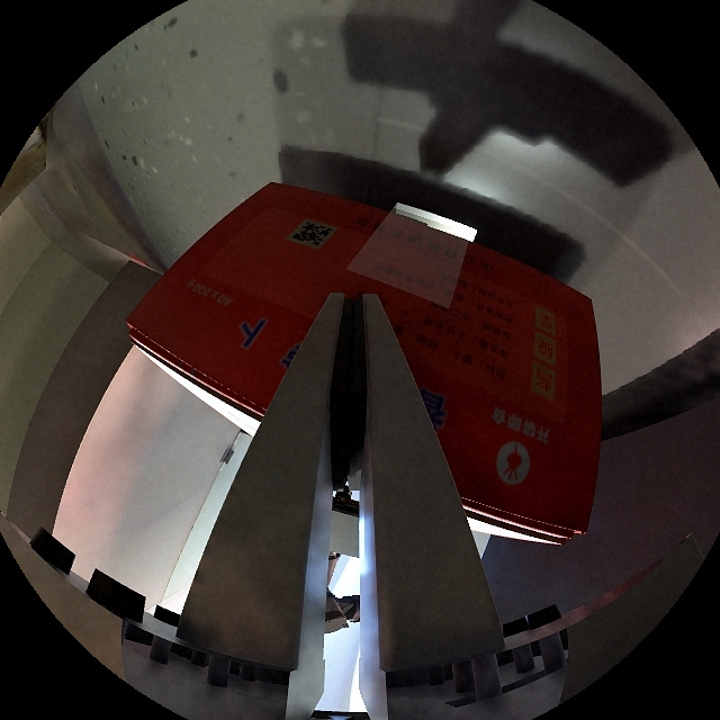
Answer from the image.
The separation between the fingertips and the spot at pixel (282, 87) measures 178 mm.
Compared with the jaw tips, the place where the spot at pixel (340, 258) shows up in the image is higher.
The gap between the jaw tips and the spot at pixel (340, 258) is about 50 mm.
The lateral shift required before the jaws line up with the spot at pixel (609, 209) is 145 mm right.
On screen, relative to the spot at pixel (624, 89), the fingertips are lower.
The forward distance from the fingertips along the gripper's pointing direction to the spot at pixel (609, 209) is 50 mm.
